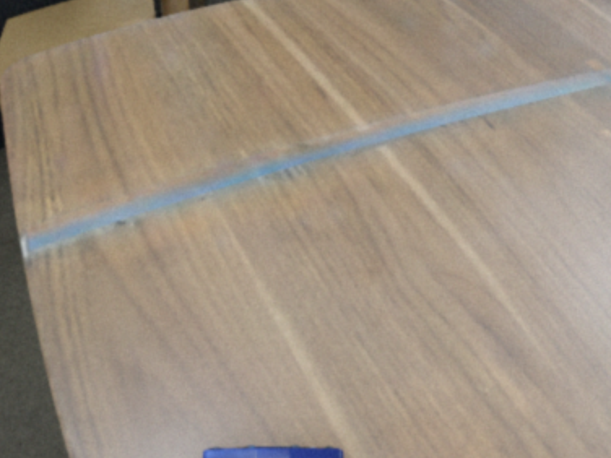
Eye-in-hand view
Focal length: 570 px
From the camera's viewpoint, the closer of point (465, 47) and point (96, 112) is point (96, 112).
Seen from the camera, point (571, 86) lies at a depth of 41 centimeters.
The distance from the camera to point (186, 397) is 23 centimeters.
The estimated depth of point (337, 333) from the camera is 26 centimeters.
